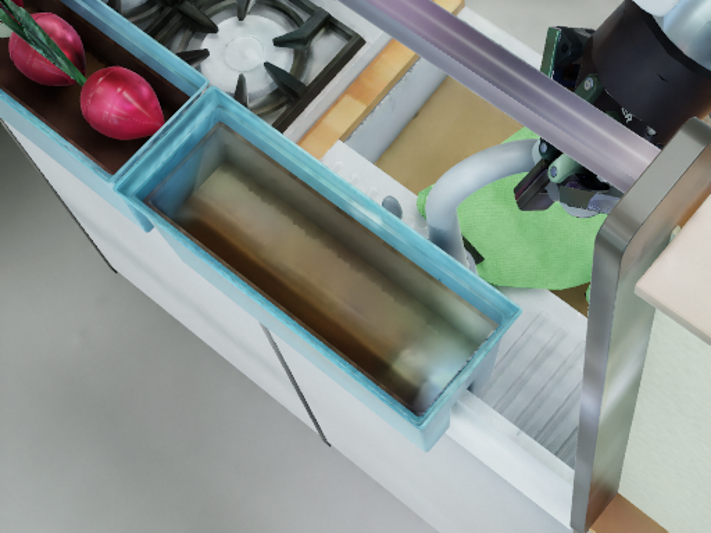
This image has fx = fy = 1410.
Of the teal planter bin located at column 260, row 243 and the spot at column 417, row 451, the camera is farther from the spot at column 417, row 451.
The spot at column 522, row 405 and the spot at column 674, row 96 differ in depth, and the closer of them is the spot at column 674, row 96.
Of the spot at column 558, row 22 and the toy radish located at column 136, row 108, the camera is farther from the spot at column 558, row 22.
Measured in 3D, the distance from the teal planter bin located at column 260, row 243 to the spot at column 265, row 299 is 81 millimeters.
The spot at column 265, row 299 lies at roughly 885 millimeters from the camera.
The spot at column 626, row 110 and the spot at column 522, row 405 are 328 millimeters apart.
